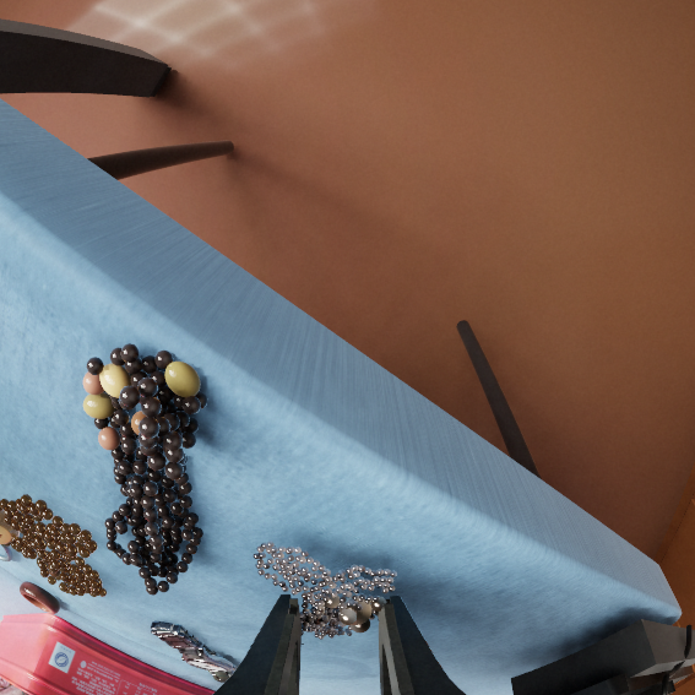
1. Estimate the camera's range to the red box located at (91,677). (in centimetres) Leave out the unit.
18.2
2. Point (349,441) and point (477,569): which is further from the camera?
point (477,569)
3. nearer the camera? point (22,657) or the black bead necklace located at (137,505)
black bead necklace located at (137,505)
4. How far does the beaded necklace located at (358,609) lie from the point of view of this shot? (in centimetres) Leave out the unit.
8.9
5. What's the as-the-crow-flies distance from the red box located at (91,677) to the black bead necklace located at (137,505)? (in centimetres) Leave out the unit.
25.7
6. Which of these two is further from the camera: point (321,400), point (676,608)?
point (676,608)
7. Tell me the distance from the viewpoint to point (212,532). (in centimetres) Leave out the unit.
10.4
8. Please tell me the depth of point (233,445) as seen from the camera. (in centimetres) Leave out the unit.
8.5
